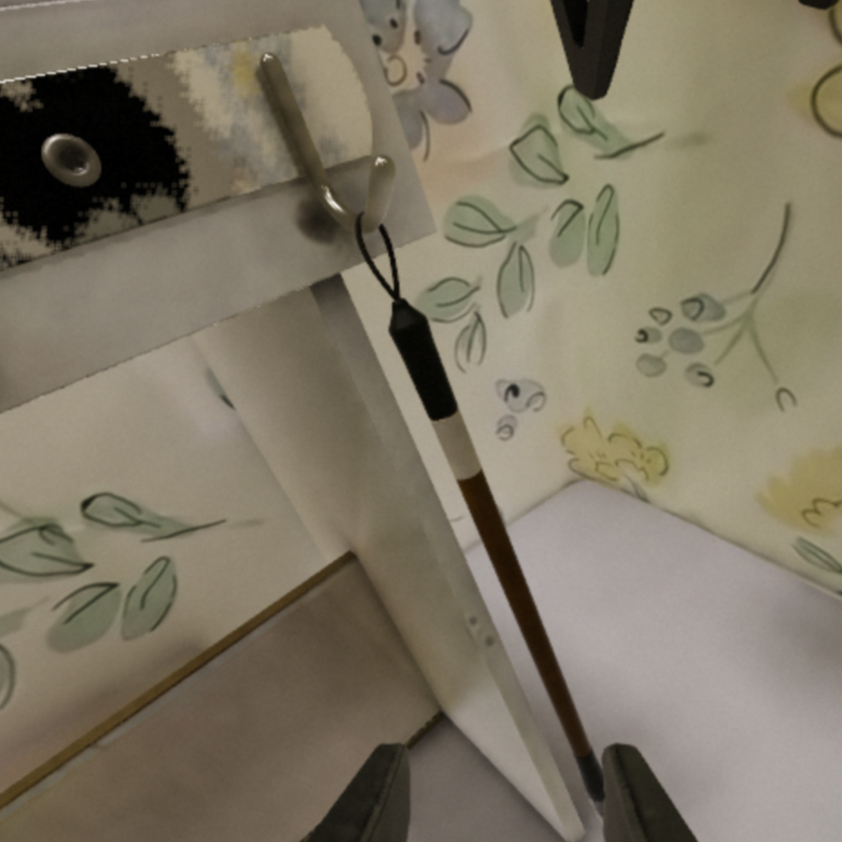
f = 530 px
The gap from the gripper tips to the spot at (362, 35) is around 16 cm.
